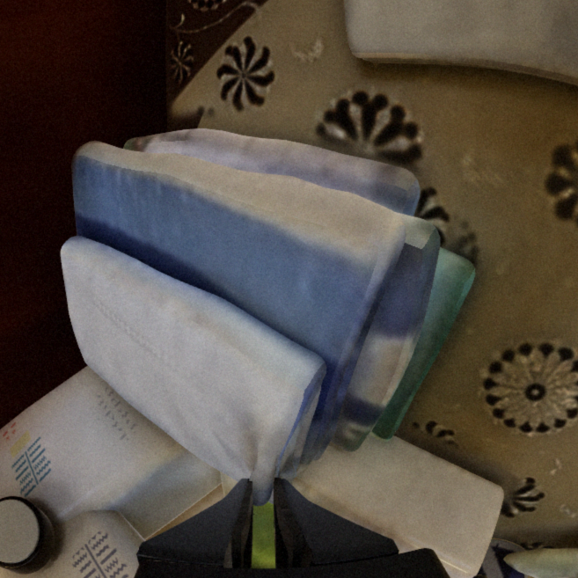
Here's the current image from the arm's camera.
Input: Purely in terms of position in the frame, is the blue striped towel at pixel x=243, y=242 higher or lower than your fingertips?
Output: The blue striped towel at pixel x=243, y=242 is higher in the frame.
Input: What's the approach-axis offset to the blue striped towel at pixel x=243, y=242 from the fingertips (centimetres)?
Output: 1.5 centimetres in the pointing direction.
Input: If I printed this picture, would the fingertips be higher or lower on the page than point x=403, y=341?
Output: In the picture, the fingertips appear lower than point x=403, y=341.
